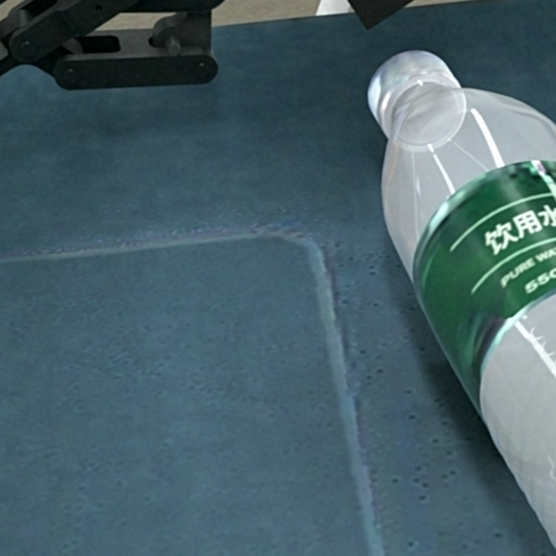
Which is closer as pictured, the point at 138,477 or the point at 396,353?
the point at 138,477

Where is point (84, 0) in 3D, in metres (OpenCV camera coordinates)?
(-0.067, -0.096, 0.553)

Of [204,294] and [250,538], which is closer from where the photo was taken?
[250,538]

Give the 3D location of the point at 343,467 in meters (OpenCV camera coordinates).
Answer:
(0.018, 0.053, 0.442)

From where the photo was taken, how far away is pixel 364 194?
0.559 metres

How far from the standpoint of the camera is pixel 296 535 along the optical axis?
0.420m

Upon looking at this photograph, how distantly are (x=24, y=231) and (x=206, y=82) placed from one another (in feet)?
0.294

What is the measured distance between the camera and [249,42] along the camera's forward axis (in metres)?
0.661

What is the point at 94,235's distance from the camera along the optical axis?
0.546 metres

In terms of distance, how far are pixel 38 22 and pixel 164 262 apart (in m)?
0.101

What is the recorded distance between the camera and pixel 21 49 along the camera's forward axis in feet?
1.845

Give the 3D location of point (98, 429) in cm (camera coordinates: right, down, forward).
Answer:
(-5.2, 4.4, 46.1)

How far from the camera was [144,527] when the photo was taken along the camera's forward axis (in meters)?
0.426

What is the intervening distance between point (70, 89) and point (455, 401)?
0.655 ft

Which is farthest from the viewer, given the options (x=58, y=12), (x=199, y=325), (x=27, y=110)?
(x=27, y=110)

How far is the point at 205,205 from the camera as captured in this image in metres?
0.558

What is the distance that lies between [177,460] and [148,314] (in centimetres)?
7.2

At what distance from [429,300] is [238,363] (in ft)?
0.233

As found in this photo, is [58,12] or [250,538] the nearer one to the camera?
[250,538]

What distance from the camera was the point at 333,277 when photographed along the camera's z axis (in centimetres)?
51.8

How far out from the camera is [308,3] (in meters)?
2.345

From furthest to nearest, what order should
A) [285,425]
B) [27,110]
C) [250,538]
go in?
[27,110] > [285,425] > [250,538]

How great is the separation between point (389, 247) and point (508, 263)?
0.118m
